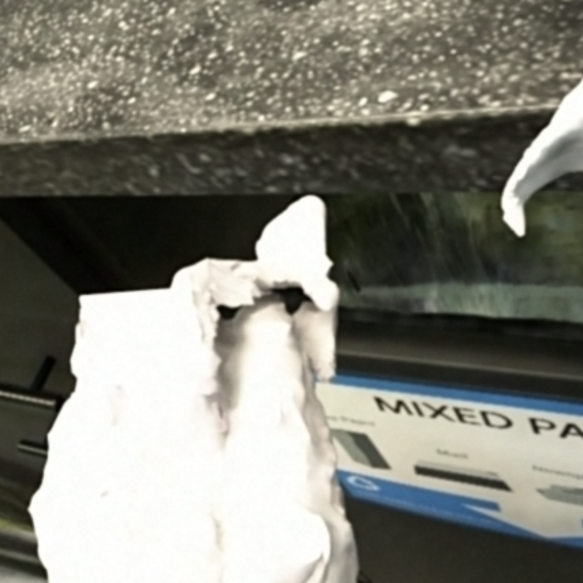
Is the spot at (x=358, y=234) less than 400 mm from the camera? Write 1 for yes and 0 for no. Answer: 0
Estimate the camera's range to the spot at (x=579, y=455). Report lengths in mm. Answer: 401 mm
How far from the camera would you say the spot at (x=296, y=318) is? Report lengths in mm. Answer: 196 mm
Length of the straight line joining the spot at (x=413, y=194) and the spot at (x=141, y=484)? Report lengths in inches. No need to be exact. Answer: 23 in
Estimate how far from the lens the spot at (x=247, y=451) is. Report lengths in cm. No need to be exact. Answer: 16 cm
